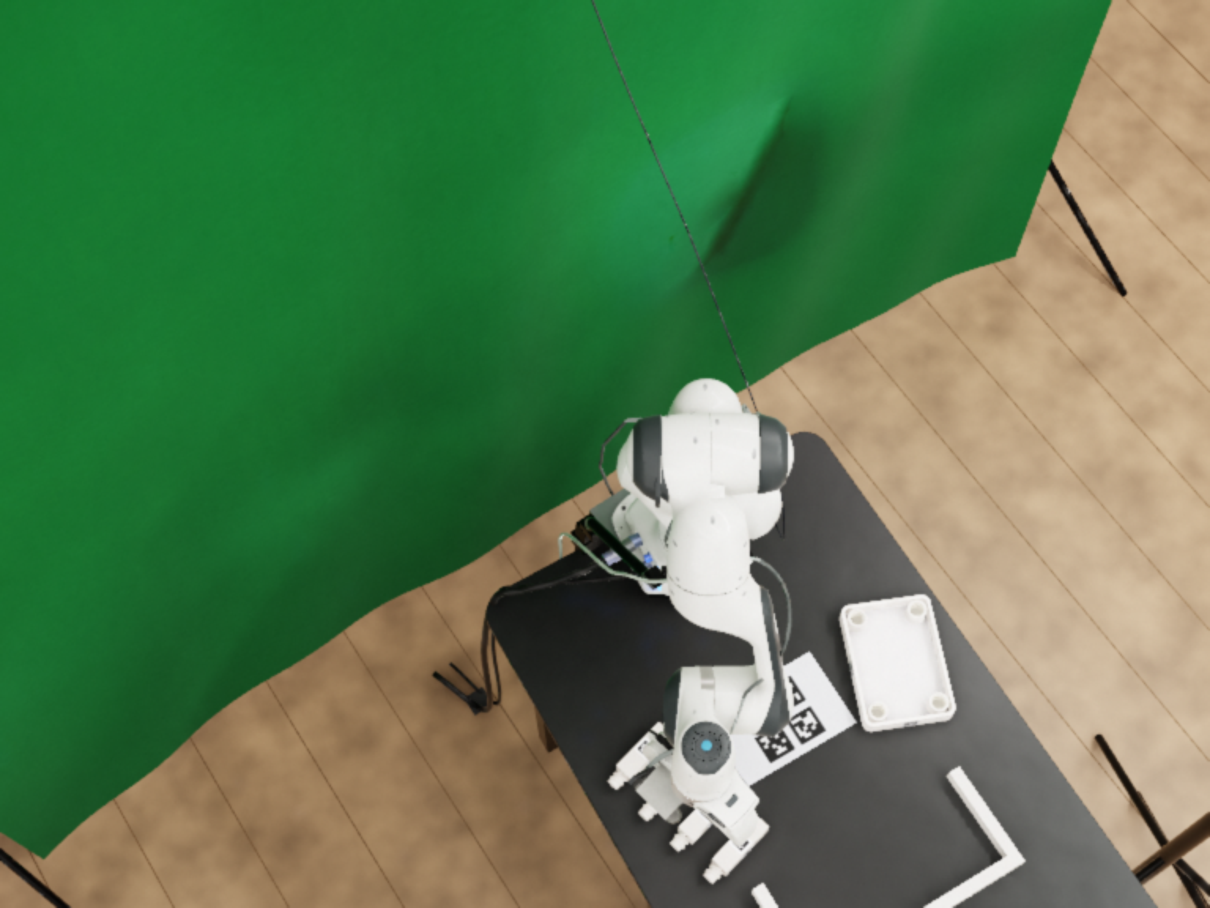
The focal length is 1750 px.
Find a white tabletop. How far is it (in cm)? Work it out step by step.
Position in the image: (889, 654)
Edges: (883, 600), (910, 725)
Apparent span = √((910 - 883)² + (725 - 600)²) = 128 px
Real span ≈ 21.6 cm
Depth = focal length · real span / apparent span = 1750 · 21.6 / 128 = 295.3 cm
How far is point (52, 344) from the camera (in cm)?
229.6
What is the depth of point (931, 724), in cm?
285.5
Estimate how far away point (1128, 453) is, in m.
3.861
